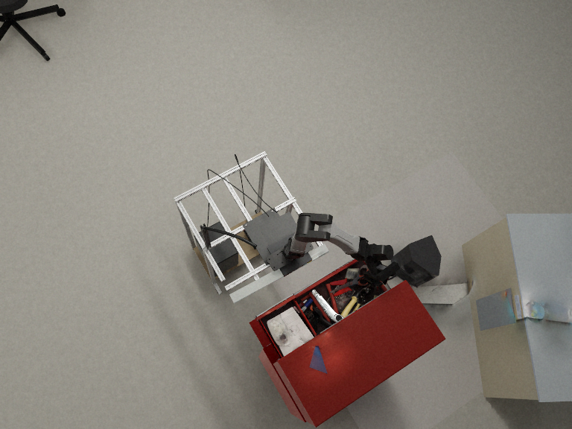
Which one is more distant from the lens: the spot at pixel x=418, y=150 or the small open red drawer at x=271, y=311? Reply in plain English.
The more distant is the spot at pixel x=418, y=150.
Looking at this photo, is the clear plastic bag at x=284, y=337 or the spot at pixel x=90, y=302 farther from where the picture was taken? Reply in plain English.
The spot at pixel x=90, y=302, by depth.
the depth at the spot at pixel x=199, y=288? Reply in plain English.
Close to 9.6 ft.
Tell me how far into the scene the spot at pixel x=344, y=165 sits, measured from the camera. Reply in plain English.
Roughly 10.7 ft from the viewpoint.
Depth reading at the spot at pixel x=293, y=331? Reply in plain English.
I'd say 6.5 ft.
How far from the spot at pixel x=418, y=150 is the small open red drawer at x=271, y=311? Reply in plain English.
Looks like 6.1 ft.
From the camera, how far is the spot at pixel x=176, y=397? Reply in plain English.
Somewhere near 9.0 ft.
